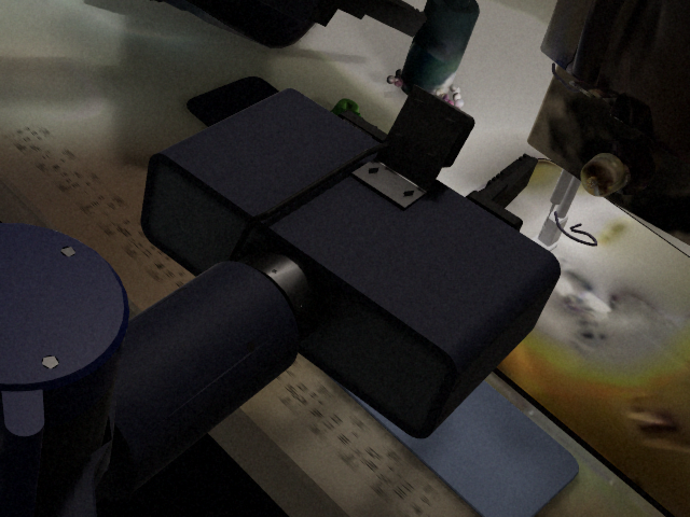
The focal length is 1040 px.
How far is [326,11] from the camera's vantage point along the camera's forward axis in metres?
0.63

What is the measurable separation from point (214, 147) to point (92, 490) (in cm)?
18.5

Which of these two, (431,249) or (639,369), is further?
(639,369)

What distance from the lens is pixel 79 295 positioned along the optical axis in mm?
249

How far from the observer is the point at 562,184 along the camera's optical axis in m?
0.61

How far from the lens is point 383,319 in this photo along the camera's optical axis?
37.0 cm

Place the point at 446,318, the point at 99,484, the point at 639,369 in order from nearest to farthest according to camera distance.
the point at 99,484 < the point at 446,318 < the point at 639,369

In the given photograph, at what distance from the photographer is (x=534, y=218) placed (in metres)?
0.68

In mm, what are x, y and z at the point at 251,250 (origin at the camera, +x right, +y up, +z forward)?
(-36, 3, 395)

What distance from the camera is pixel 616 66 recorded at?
0.50m

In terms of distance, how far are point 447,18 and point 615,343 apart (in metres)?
0.25

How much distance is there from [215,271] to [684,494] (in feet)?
0.99

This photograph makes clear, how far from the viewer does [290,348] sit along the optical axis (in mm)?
366

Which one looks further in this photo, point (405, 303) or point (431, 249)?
point (431, 249)

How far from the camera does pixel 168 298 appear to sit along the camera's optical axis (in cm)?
35.3

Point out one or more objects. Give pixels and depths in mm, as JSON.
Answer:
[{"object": "sewing machine needle bar", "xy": [557, 194], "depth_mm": 613}, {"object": "knob", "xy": [602, 181], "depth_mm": 491}]

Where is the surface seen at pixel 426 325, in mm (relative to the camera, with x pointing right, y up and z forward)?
(29, -24, 366)

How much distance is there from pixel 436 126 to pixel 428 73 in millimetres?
323
